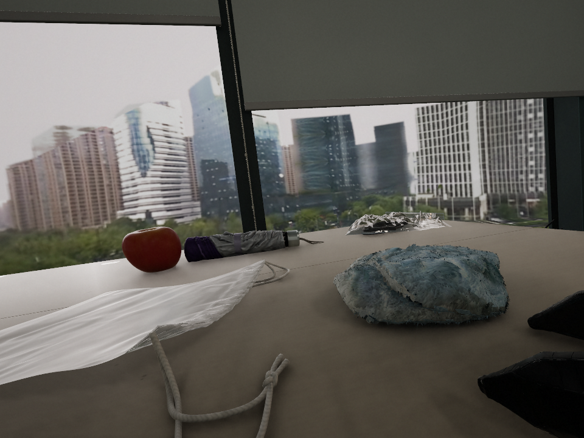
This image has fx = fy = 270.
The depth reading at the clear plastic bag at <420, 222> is 24 inches.
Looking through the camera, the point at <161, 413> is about 6 inches away.
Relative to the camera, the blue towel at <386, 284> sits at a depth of 8 inches.
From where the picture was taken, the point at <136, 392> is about 7 inches away.
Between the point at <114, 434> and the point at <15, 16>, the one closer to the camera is the point at <114, 434>.
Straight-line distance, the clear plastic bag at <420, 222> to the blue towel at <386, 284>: 19 inches.
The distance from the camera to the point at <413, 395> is 5 inches.
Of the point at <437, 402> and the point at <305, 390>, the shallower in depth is the point at <437, 402>.
